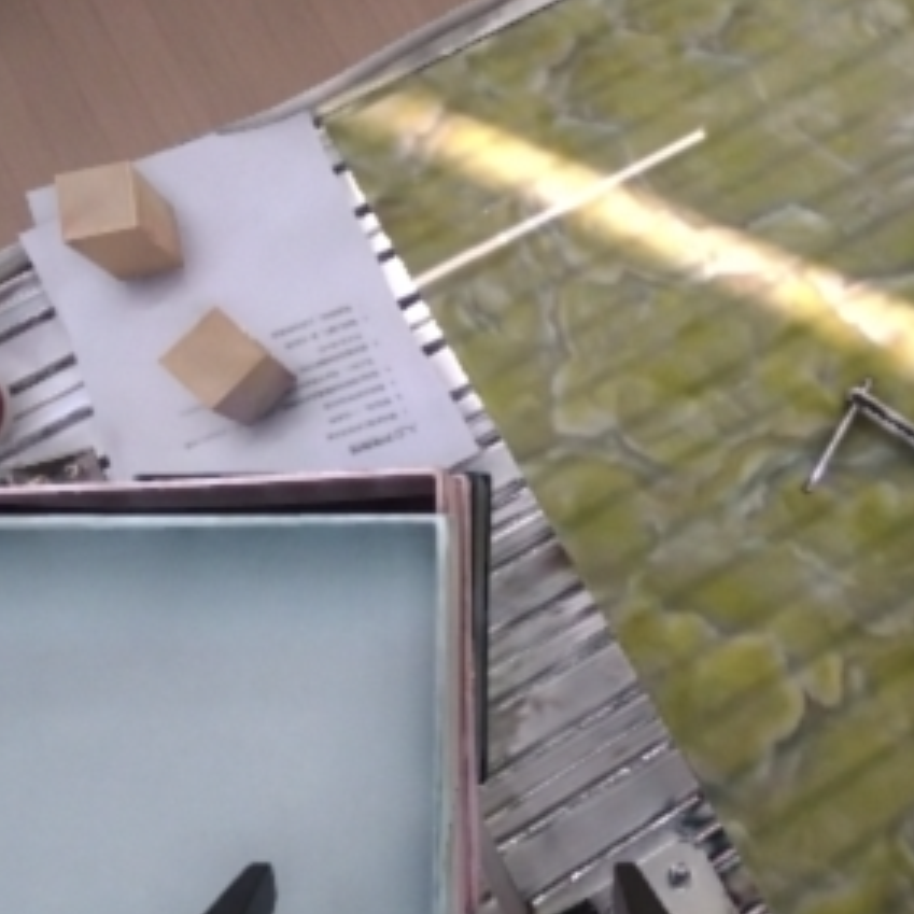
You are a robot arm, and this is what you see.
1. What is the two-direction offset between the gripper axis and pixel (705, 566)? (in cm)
Move 16 cm right and 5 cm down.
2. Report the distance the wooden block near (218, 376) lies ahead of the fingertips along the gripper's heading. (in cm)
23 cm from the fingertips.
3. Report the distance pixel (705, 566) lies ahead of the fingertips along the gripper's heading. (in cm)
25 cm from the fingertips.
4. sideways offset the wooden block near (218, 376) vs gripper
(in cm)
It comes to 16 cm left.
